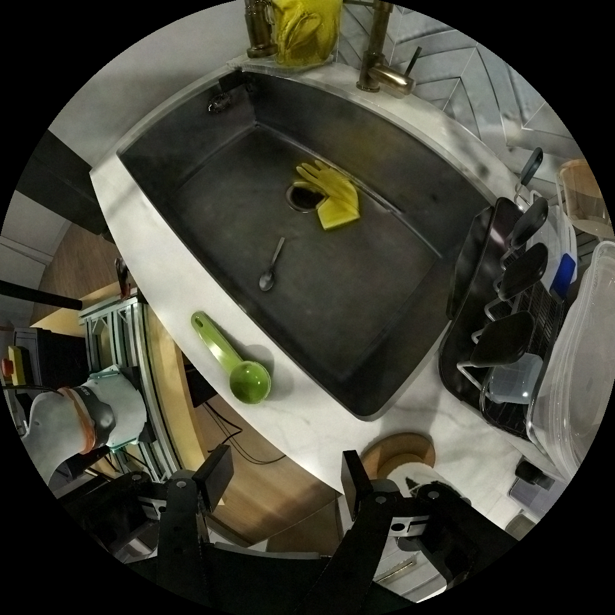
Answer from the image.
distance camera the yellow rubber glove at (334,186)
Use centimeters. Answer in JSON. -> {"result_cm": 48.0}
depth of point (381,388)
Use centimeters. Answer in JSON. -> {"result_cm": 26.3}
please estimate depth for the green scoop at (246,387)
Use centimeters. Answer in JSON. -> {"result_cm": 20.4}
